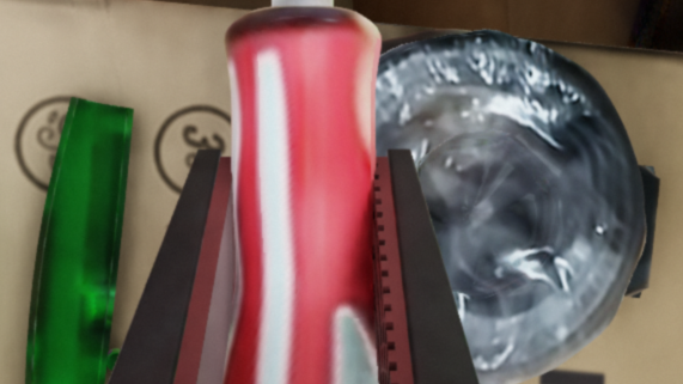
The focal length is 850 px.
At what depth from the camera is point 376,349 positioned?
0.155m

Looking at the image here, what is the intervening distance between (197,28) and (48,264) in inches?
4.09

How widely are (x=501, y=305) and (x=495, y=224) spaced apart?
29mm

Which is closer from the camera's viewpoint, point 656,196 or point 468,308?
point 468,308

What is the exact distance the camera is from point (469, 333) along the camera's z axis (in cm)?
30.0

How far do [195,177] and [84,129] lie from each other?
0.530 feet

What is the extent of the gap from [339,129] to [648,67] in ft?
0.897

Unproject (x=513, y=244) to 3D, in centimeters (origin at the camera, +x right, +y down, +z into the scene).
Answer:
(6.3, 1.9, 31.2)

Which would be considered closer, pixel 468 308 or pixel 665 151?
pixel 468 308

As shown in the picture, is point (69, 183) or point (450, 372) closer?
point (450, 372)

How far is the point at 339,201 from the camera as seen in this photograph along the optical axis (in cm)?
15.2

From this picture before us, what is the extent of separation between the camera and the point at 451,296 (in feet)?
0.425

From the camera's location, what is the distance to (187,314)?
0.415ft

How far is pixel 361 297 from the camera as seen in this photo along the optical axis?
15.5 cm

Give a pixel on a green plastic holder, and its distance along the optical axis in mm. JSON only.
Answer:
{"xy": [61, 317], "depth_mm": 303}

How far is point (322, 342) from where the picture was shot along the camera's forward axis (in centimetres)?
14.9

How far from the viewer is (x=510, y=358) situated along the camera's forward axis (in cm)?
30.6

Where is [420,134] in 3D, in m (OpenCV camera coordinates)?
(0.027, -0.019, 0.290)
